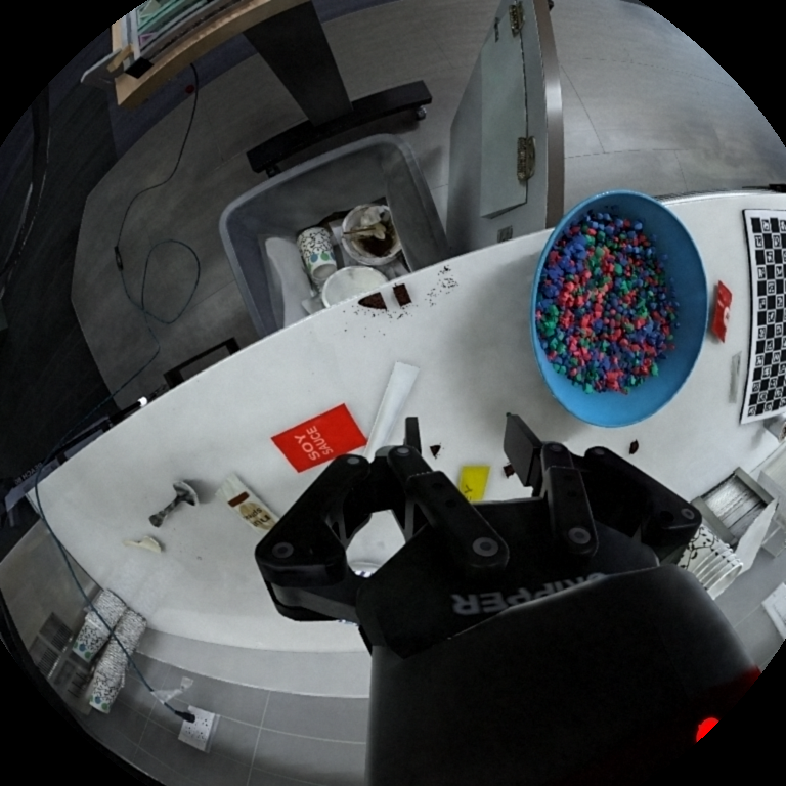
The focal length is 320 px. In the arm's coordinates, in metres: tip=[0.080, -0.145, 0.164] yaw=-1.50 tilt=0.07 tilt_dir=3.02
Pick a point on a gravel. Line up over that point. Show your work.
Gravel: pixel (653, 344)
Spot straight below the gripper: (441, 368)
Offset right in the picture ≈ 0.181 m
Offset up in the picture ≈ 0.041 m
Picture right, in the arm's axes = (cos(yaw), sin(yaw)) = (cos(-1.50), sin(-1.50)) = (0.071, -0.997)
Picture up, in the arm's axes = (-sin(yaw), cos(yaw)) = (0.997, 0.071)
Move = offset right × picture right + offset up × picture up = 0.181 × (0.071, -0.997) + 0.041 × (0.997, 0.071) = (0.054, -0.178) m
Target = tip + move = (0.080, -0.145) + (0.054, -0.178) = (0.134, -0.323) m
Length of the move = √(0.054² + (-0.178)²) = 0.186 m
Lined up to begin with (within 0.02 m)? 0.186 ≥ 0.02, so no
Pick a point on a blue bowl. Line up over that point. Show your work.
Blue bowl: pixel (674, 366)
Spot straight below the gripper: (441, 368)
Offset right in the picture ≈ 0.204 m
Offset up in the picture ≈ 0.027 m
Picture right, in the arm's axes = (cos(yaw), sin(yaw)) = (cos(-1.50), sin(-1.50)) = (0.071, -0.997)
Picture up, in the arm's axes = (-sin(yaw), cos(yaw)) = (0.997, 0.071)
Move = offset right × picture right + offset up × picture up = 0.204 × (0.071, -0.997) + 0.027 × (0.997, 0.071) = (0.041, -0.201) m
Target = tip + move = (0.080, -0.145) + (0.041, -0.201) = (0.121, -0.346) m
Length of the move = √(0.041² + (-0.201)²) = 0.205 m
Lined up to begin with (within 0.02 m)? 0.205 ≥ 0.02, so no
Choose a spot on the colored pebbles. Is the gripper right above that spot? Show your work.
Colored pebbles: pixel (621, 284)
Spot straight below the gripper: (441, 368)
Offset right in the picture ≈ 0.141 m
Offset up in the picture ≈ 0.086 m
Picture right, in the arm's axes = (cos(yaw), sin(yaw)) = (cos(-1.50), sin(-1.50)) = (0.071, -0.997)
Picture up, in the arm's axes = (-sin(yaw), cos(yaw)) = (0.997, 0.071)
Move = offset right × picture right + offset up × picture up = 0.141 × (0.071, -0.997) + 0.086 × (0.997, 0.071) = (0.096, -0.134) m
Target = tip + move = (0.080, -0.145) + (0.096, -0.134) = (0.176, -0.279) m
Length of the move = √(0.096² + (-0.134)²) = 0.165 m
Lined up (within 0.02 m)? 0.165 ≥ 0.02, so no
